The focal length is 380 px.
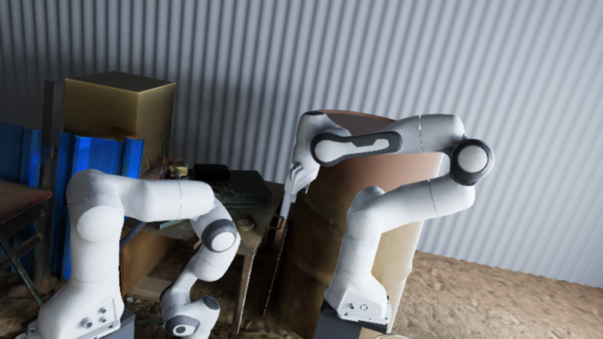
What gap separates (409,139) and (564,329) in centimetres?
178.2

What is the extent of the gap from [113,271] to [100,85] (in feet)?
3.070

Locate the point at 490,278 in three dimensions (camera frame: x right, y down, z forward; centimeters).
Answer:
(120.0, 69.1, 243.8)

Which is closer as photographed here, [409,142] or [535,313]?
[409,142]

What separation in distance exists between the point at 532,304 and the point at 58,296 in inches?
94.36

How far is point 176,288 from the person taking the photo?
4.346ft

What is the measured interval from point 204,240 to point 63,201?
0.932 m

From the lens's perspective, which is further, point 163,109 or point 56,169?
point 163,109

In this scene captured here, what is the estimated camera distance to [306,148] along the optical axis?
3.940ft

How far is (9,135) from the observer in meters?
1.581

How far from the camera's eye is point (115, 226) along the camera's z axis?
2.816 feet

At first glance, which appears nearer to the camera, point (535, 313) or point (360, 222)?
point (360, 222)

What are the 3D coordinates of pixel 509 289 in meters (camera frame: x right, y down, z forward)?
(1.277, 0.738, 2.349)

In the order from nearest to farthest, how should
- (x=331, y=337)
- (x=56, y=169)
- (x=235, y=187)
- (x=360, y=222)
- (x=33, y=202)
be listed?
1. (x=360, y=222)
2. (x=331, y=337)
3. (x=33, y=202)
4. (x=56, y=169)
5. (x=235, y=187)

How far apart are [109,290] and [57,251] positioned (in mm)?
873

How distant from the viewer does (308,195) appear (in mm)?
1524

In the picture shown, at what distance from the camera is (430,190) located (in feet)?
3.454

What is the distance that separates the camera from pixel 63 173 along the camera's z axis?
1612mm

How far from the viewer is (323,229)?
4.883 ft

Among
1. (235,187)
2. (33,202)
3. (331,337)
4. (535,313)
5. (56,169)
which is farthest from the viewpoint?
(535,313)

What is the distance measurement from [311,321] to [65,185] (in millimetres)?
1179

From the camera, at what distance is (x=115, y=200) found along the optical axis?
2.902 feet

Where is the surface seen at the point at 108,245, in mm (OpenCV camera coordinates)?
(-464, 183, 924)
